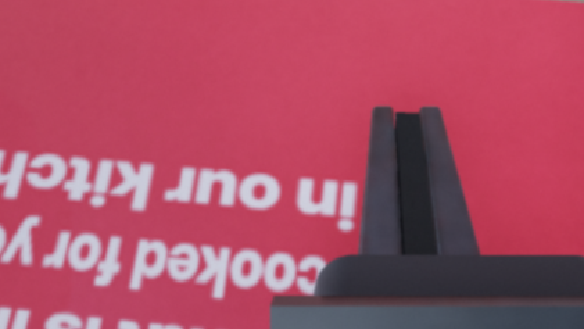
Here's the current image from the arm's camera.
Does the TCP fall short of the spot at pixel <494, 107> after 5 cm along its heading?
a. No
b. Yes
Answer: a.
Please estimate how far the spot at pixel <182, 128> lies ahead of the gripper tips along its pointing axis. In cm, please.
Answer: 3.4 cm
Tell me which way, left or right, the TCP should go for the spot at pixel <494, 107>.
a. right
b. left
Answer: a.
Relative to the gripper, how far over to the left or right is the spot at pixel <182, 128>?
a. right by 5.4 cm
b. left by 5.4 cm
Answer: b.
